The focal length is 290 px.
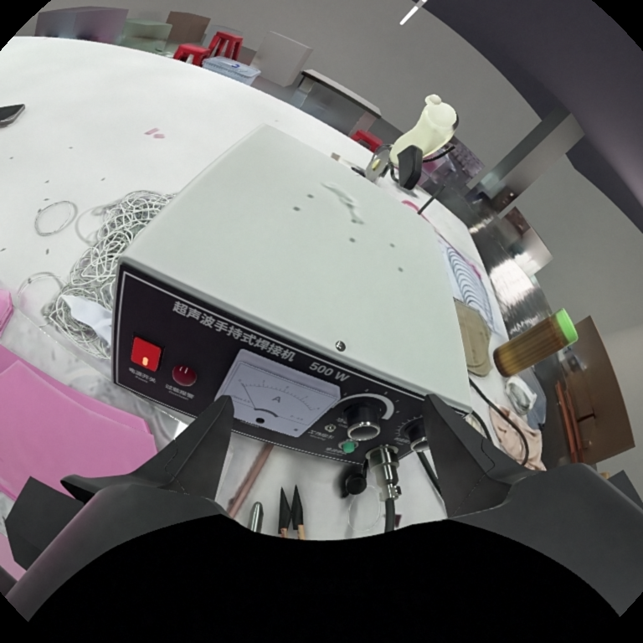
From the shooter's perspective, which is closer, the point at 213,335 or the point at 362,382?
the point at 213,335

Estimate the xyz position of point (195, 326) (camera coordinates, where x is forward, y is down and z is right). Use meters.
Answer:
(0.142, 0.003, -0.066)

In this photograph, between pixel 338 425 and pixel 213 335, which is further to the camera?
pixel 338 425

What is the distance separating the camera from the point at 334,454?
23.0cm

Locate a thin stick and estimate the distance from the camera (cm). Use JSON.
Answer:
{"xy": [244, 488], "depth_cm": 19.7}

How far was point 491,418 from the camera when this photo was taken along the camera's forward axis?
1.398 ft

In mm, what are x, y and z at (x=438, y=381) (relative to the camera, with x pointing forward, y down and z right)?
(194, 43, 84)

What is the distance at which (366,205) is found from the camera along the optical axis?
0.279 metres

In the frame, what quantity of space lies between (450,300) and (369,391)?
150mm

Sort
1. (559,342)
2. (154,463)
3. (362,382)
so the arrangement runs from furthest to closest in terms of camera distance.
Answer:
(559,342)
(362,382)
(154,463)

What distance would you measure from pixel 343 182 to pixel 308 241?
0.424ft

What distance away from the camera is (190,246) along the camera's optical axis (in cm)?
14.3

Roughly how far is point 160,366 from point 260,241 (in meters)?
0.101

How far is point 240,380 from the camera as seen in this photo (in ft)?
0.509

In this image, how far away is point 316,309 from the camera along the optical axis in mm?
168

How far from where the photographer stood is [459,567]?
0.011 m

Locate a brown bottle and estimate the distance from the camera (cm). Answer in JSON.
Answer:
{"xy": [537, 339], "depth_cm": 45.2}

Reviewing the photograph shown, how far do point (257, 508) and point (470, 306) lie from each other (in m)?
0.591

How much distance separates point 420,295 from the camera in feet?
0.791

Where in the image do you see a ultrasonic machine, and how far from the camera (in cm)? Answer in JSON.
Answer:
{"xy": [231, 261], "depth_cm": 15.3}
